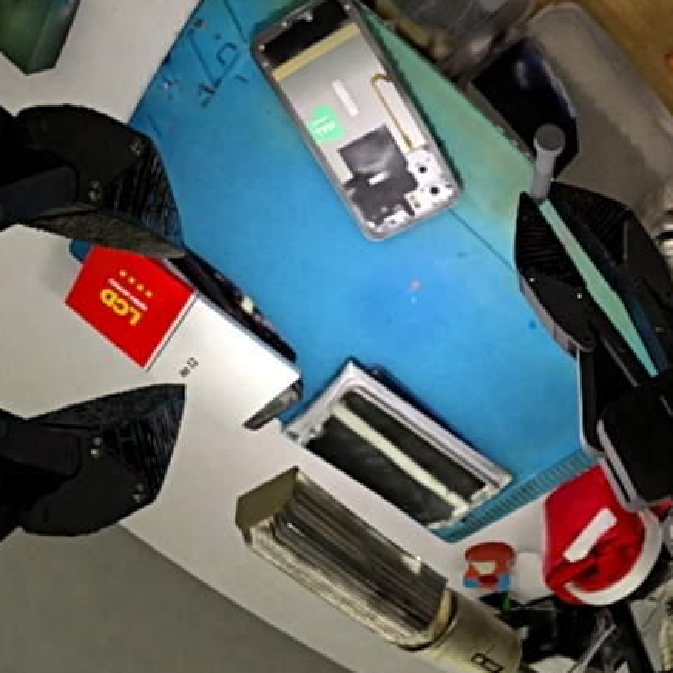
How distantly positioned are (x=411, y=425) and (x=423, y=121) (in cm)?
22.2

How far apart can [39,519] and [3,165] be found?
7.2 cm

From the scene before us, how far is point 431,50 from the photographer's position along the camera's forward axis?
15.14 inches

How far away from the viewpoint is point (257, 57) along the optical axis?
0.33 metres

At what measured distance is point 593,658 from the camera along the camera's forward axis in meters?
0.50

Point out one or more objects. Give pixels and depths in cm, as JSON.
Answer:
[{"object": "flat rectangular slab", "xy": [309, 411], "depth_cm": 46.2}, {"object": "grey screwdriver", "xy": [548, 147], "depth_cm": 22.8}, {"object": "open silver smartphone", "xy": [332, 82], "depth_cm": 33.3}, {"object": "dark green box", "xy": [20, 20], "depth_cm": 31.4}]

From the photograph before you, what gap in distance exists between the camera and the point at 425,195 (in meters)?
0.36

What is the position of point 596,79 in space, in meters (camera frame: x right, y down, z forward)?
(0.192, -0.195, 0.383)

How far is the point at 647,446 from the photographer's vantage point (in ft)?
0.69

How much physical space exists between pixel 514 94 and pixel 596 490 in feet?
1.04

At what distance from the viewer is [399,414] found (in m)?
0.44

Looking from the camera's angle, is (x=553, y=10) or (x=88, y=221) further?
(x=553, y=10)

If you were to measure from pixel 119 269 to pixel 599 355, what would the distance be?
12.44 inches

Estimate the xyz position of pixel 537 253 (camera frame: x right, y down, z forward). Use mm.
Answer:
(98, -41, 274)

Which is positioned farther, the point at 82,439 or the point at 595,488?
the point at 595,488

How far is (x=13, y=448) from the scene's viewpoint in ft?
0.32

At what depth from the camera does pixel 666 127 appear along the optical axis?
0.38 meters

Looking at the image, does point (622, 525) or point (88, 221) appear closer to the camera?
point (88, 221)
